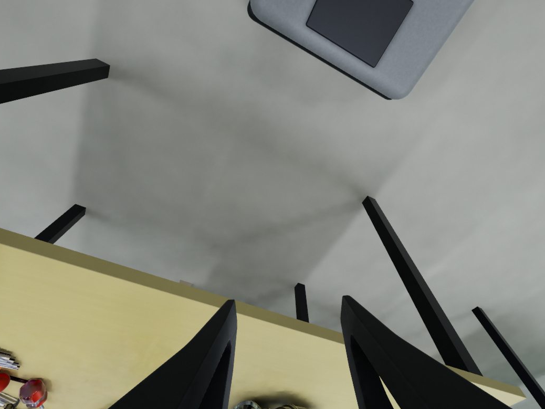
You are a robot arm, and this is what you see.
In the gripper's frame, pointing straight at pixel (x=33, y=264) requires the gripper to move down.
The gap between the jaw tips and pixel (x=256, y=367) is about 368 mm.
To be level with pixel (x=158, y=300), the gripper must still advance 168 mm.
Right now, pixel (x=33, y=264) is 318 mm from the gripper tips.
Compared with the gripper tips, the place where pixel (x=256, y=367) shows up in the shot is lower.
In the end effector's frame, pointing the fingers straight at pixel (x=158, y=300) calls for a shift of 149 mm to the left and 146 mm down.
